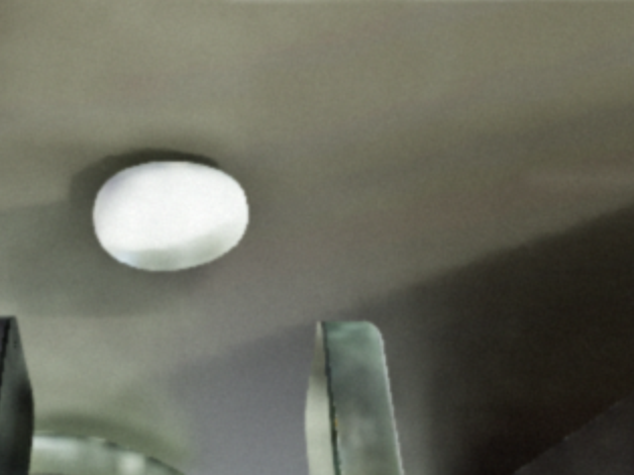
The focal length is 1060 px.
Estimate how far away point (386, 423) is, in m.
0.108
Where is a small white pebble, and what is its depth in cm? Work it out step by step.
Position in the image: (162, 199)
Endpoints: (92, 216), (248, 216)
Apparent size = 248 - 92 = 156 px
Physical size ≈ 2.1 cm
Distance from the camera = focal length × physical size / apparent size = 1060 × 2.1 / 156 = 14.3 cm
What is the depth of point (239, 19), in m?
0.114
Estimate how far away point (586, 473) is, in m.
0.279
